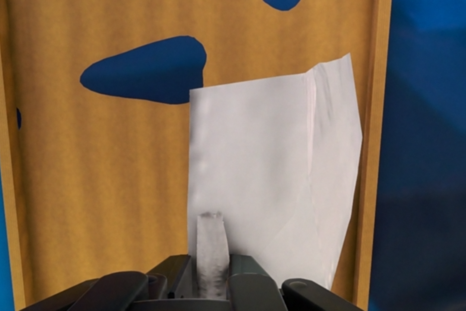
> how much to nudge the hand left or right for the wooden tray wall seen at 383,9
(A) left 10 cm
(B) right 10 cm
B
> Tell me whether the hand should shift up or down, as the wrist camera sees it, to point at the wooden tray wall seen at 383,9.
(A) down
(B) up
B
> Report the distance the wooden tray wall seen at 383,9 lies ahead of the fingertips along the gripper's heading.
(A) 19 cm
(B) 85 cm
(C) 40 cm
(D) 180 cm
A
